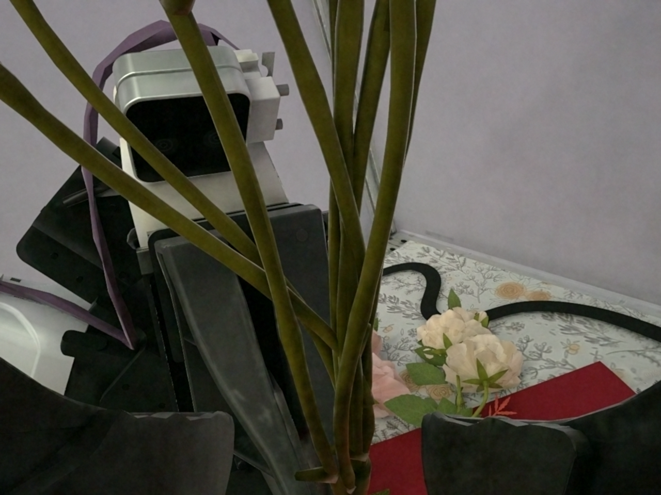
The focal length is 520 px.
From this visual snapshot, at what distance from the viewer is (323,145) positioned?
7.2cm

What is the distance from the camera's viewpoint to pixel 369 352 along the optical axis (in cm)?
9.6

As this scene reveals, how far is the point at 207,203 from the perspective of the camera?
86 millimetres

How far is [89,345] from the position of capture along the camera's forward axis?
0.268 meters

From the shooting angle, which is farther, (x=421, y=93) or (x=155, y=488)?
(x=421, y=93)

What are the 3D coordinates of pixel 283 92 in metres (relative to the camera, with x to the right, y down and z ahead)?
(-0.017, -0.056, 0.187)

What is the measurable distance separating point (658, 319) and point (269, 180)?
22.51 inches

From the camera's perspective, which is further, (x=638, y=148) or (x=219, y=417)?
(x=638, y=148)

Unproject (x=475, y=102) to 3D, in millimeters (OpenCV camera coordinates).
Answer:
(195, -195, 698)

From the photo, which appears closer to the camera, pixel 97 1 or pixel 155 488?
pixel 155 488

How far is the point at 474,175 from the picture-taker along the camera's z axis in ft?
2.519

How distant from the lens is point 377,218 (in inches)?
2.71

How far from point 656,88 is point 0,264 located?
78.1 centimetres

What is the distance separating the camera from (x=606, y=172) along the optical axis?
23.58 inches

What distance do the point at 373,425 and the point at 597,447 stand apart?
6.2 centimetres

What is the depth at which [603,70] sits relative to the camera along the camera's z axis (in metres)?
0.543
